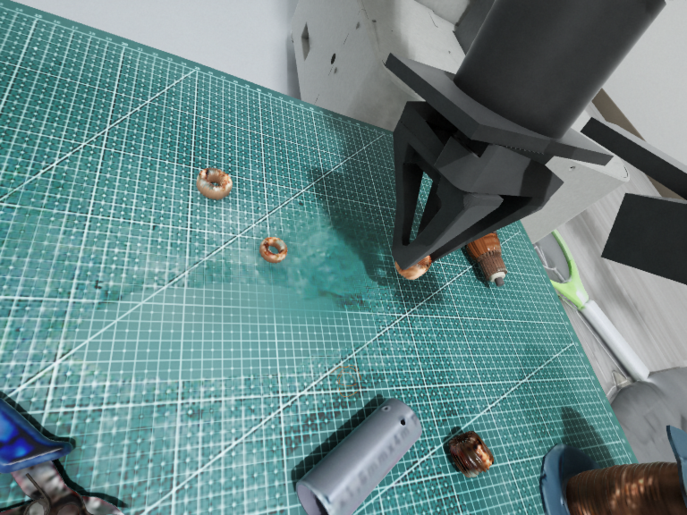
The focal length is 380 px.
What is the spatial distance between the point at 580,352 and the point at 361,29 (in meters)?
0.423

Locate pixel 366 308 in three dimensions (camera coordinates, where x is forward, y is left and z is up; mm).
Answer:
(255, -15, -34)

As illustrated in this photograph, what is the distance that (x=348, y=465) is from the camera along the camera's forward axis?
171mm

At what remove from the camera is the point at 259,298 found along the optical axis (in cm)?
22.3

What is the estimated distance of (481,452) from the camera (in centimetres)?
21.2

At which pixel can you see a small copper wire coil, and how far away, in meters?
[283, 248], 0.241 meters

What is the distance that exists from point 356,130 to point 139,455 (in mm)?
306

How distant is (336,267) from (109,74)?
0.201 metres

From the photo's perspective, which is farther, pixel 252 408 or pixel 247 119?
pixel 247 119

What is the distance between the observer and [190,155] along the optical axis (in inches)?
10.01

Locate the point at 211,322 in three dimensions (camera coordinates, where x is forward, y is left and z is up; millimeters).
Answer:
(202, 71, -35)

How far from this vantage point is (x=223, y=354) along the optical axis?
0.643ft

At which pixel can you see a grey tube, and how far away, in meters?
(322, 494), 0.159 meters

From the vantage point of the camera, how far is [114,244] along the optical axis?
0.657 feet

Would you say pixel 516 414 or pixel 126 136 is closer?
pixel 126 136

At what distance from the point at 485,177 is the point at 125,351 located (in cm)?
17.9

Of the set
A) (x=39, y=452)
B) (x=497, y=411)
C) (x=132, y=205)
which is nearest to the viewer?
(x=39, y=452)

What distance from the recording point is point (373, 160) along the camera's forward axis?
350 mm

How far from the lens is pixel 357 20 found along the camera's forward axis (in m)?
0.471
